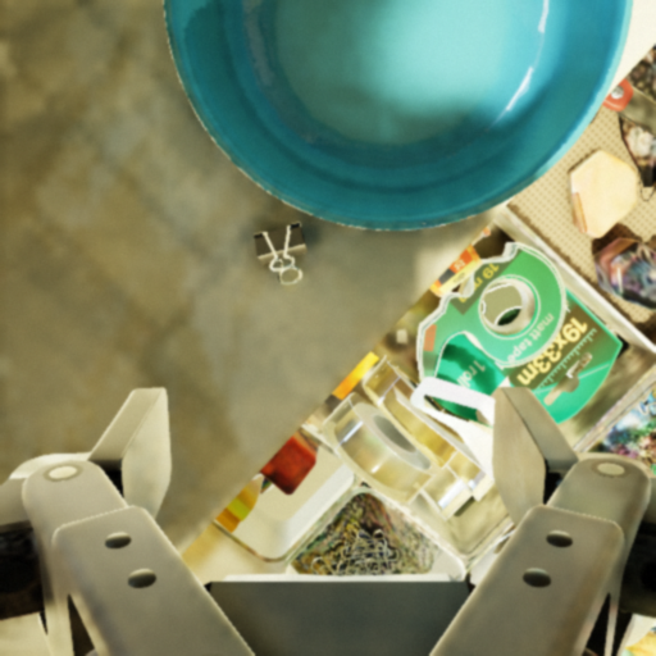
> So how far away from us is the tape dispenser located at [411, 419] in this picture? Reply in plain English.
I'd say 39.4 cm.
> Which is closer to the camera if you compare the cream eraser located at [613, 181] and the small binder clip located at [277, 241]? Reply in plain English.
That's the small binder clip.
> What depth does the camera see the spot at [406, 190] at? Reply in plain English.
22.6 cm.
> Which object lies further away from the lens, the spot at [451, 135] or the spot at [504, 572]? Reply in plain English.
The spot at [451, 135], I'd say.
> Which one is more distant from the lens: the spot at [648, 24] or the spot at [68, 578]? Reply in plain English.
The spot at [648, 24], by depth.
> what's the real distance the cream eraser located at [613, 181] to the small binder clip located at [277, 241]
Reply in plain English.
The distance is about 26.1 cm.
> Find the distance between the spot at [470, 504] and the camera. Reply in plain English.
46.3 cm.
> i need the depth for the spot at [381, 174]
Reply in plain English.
Somewhere near 23.1 cm.
